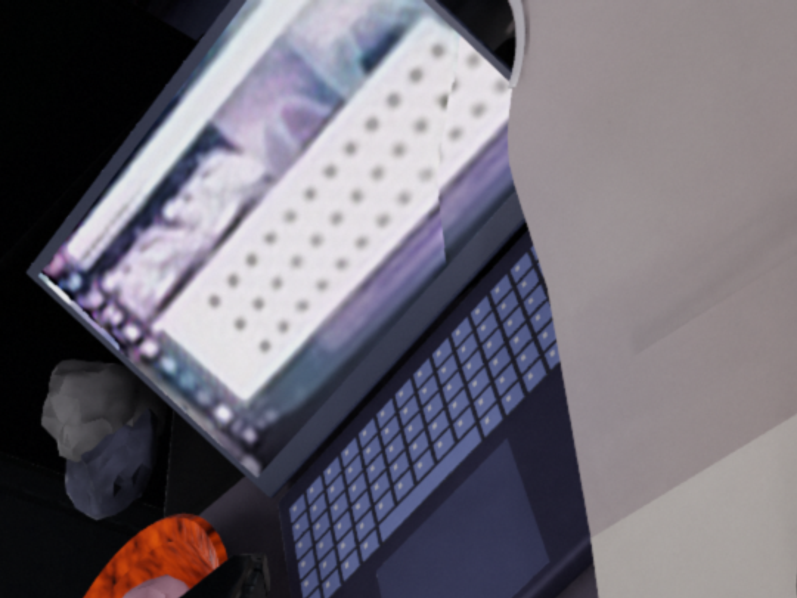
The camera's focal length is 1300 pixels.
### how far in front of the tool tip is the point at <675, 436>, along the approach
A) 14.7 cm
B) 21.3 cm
B)

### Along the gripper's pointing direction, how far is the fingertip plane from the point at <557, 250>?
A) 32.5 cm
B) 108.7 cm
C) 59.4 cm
A)

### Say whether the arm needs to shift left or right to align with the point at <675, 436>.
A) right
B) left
A)

